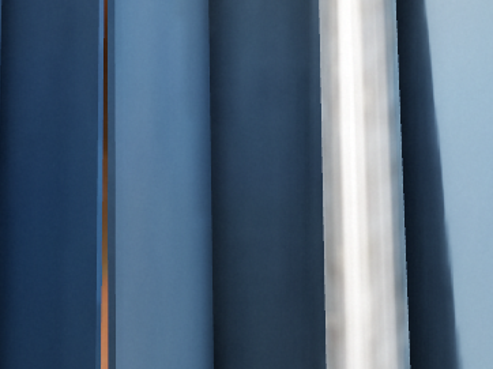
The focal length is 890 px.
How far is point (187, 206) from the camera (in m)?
0.160
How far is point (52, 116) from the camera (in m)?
0.136
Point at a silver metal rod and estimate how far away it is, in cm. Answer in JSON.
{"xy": [377, 311], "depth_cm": 14.0}
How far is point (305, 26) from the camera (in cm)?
17.1
